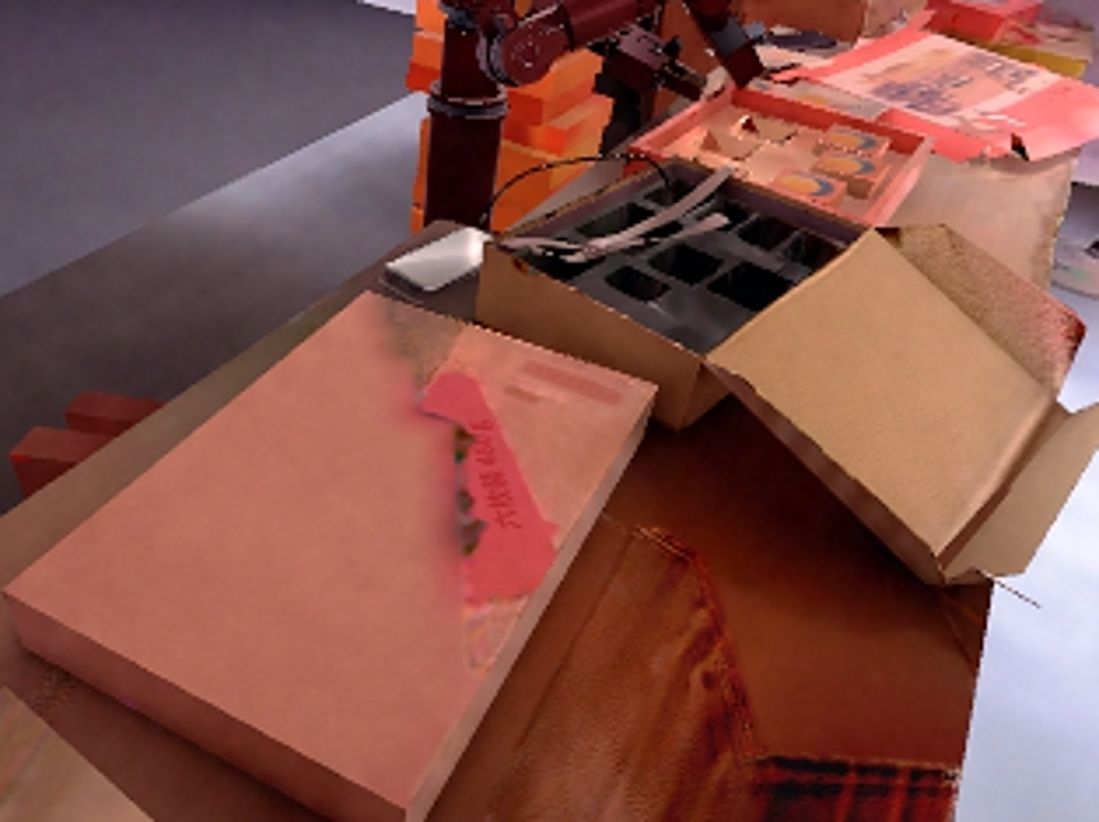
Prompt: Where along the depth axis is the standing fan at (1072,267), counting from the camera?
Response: 106.5 inches

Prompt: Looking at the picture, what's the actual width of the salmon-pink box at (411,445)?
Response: 12.3 inches

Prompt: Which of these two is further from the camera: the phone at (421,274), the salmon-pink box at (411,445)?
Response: The phone

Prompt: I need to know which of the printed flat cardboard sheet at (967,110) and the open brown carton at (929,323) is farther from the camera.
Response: The printed flat cardboard sheet

